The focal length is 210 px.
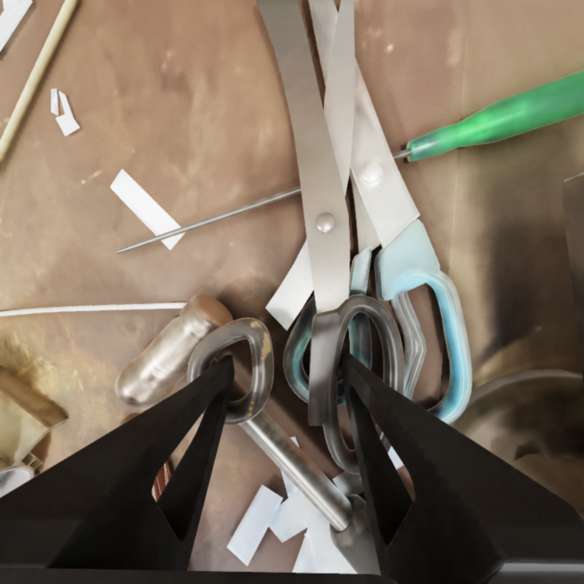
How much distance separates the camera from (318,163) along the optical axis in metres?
0.100

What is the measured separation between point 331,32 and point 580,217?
133mm

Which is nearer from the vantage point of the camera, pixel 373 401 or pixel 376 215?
pixel 373 401

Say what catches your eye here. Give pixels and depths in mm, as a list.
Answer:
- green-handled screwdriver (550, 109): 90 mm
- dark grey scissors (324, 190): 101 mm
- thin white strip (122, 306): 141 mm
- white paper strip (243, 538): 135 mm
- thin pale yellow rod (49, 43): 134 mm

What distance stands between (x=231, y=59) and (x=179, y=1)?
50mm

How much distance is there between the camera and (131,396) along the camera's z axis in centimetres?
11.1

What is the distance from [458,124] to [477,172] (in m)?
0.029

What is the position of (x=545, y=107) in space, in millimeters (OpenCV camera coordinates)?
(110, -80, 89)

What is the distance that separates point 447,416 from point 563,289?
0.295ft

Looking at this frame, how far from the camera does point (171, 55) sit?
0.419 feet

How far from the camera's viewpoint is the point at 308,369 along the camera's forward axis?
12.8 cm

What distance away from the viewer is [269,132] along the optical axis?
12.2cm

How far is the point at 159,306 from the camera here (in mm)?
136

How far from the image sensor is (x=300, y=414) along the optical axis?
0.130m

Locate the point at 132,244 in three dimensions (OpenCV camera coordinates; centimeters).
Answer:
(-10.4, -3.1, 13.5)

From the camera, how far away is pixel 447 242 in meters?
0.112

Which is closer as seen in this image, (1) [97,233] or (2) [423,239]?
(2) [423,239]
